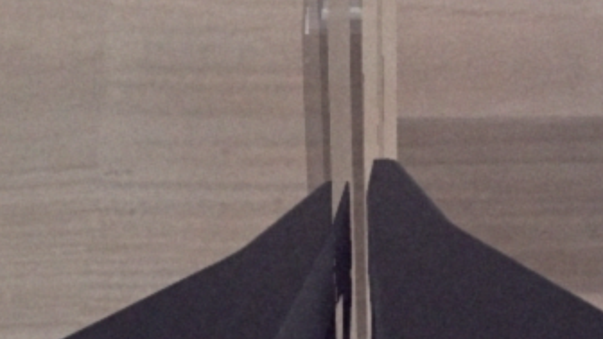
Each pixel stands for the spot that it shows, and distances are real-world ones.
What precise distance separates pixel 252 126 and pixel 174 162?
0.022m

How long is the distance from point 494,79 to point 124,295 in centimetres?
11.1

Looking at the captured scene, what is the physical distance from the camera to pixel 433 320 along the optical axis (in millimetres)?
72

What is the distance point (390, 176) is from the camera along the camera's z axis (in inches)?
4.71

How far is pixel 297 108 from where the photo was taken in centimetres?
28.1

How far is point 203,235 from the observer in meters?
0.296

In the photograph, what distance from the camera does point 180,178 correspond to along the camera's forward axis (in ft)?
0.952

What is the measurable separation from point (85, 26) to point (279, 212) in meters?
0.065

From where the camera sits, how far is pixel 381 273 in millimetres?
83

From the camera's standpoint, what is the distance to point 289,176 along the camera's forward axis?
0.943 ft

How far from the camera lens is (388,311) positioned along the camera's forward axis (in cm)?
7.4

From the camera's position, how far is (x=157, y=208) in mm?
294

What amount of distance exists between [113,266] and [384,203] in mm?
204

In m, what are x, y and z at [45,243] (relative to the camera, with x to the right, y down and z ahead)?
(-0.065, 0.019, 0.300)

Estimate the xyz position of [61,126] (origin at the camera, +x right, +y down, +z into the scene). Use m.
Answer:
(-0.058, -0.010, 0.288)

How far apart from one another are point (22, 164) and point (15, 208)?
1.3cm

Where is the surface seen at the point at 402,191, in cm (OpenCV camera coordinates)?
(1.0, 0.2, 11.2)
